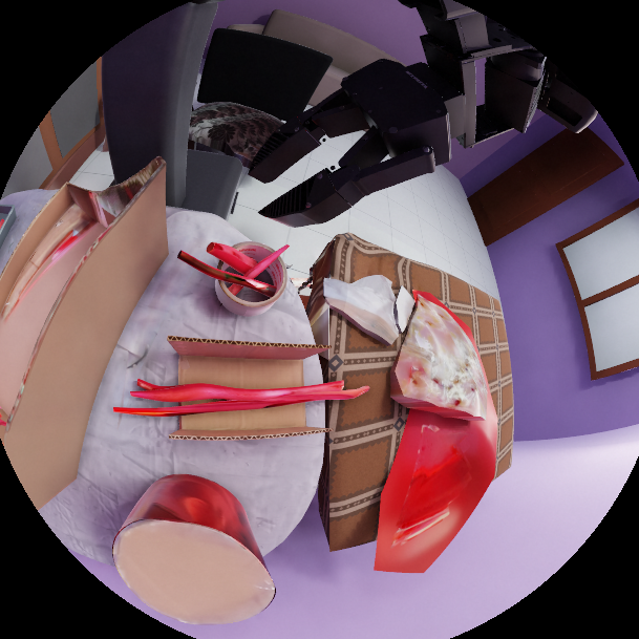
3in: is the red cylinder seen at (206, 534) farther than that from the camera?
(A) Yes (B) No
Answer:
A
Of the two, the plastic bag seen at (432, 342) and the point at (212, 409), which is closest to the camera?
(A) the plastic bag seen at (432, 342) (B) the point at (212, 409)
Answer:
B
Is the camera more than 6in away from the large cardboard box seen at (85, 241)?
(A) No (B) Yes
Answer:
B
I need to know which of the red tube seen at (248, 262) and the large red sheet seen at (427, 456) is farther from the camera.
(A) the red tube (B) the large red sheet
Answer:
B
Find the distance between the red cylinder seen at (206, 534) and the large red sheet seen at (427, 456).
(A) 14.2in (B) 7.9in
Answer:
A
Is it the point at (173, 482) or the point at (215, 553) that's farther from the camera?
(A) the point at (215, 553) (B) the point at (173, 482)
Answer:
B
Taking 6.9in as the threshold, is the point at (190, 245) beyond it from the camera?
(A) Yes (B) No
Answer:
A
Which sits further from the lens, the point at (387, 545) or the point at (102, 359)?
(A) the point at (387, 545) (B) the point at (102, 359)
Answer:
A
